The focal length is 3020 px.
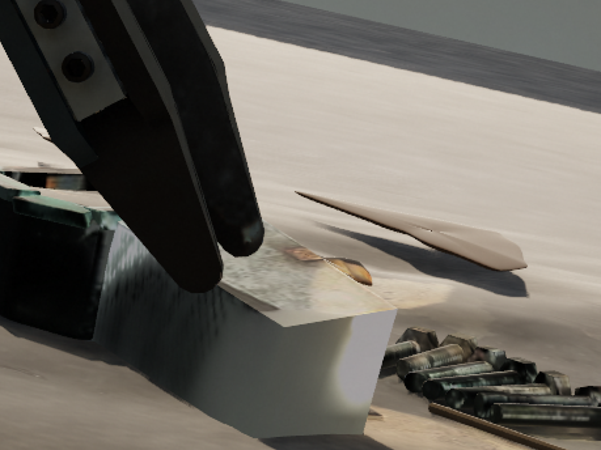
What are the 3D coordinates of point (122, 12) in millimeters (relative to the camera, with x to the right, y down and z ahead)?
(-30, -36, 506)

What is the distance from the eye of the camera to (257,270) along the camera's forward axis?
1334 mm

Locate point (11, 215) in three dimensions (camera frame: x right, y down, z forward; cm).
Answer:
(-13.6, -0.5, 142.0)

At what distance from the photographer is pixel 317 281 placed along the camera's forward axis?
4.348 feet

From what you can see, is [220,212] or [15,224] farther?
[15,224]

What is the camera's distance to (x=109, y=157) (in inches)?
20.07

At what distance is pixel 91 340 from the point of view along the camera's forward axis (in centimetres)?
140.0

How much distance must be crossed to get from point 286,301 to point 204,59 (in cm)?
73.5

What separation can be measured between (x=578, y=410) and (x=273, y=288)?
7.20 inches

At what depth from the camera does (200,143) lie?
22.16 inches

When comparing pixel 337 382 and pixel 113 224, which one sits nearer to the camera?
pixel 337 382

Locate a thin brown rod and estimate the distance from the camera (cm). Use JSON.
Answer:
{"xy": [532, 444], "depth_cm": 135.7}

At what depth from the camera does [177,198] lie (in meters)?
0.511

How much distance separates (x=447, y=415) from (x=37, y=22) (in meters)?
0.897

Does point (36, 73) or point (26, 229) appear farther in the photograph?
point (26, 229)

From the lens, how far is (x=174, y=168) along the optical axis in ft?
1.673

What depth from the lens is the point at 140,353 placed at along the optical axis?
1361 mm

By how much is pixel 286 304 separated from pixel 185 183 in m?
0.780
